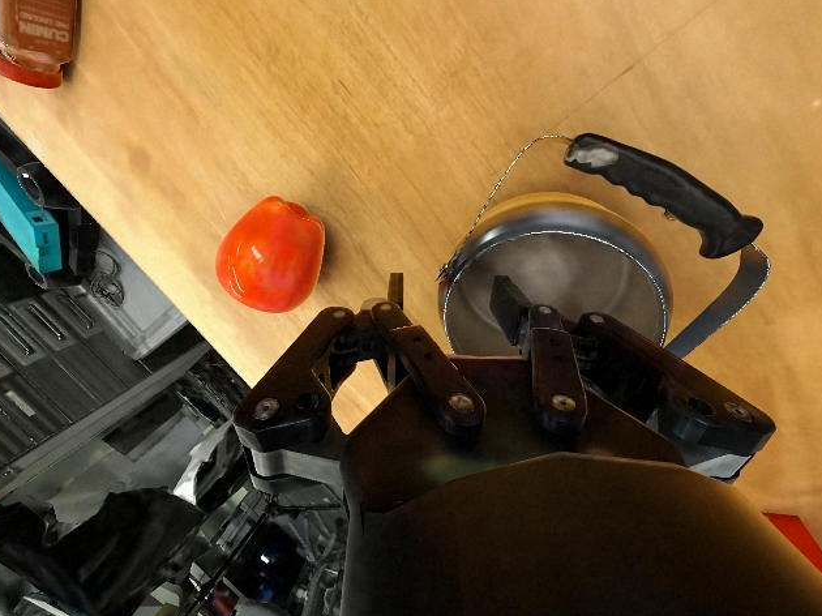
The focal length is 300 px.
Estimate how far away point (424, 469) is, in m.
0.065
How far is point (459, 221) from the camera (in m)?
0.212
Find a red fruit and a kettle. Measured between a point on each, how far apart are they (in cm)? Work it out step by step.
Red fruit: pixel (262, 255), depth ≈ 20.0 cm
Kettle: pixel (553, 249), depth ≈ 19.7 cm
Difference across the image ≈ 19.2 cm
Depth difference = 20.0 - 19.7 = 0.3 cm
Distance = sqrt(difference across the image^2 + depth difference^2) = sqrt(19.2^2 + 0.3^2) = 19.2 cm
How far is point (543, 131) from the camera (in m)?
0.175
